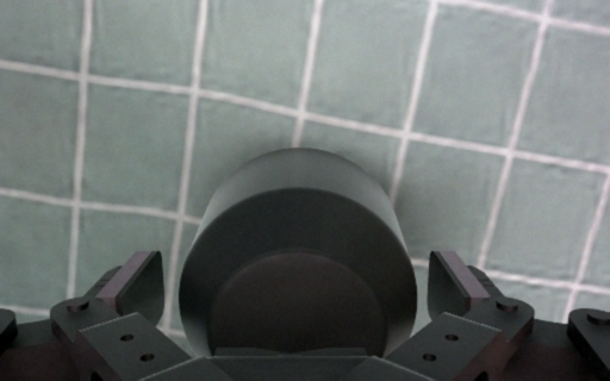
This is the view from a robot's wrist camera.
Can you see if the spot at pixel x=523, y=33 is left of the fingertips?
no
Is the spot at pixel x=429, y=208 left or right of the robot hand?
right
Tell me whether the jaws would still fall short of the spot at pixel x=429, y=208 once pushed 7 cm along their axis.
no
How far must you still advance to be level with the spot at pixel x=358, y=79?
2.7 cm
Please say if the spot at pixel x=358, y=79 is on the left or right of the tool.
right
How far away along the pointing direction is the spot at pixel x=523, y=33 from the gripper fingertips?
2.6 cm
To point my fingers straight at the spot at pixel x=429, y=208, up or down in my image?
up
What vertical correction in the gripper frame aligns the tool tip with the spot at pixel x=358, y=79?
up: 6.2 cm
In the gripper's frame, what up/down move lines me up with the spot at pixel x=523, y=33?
up: 7.7 cm
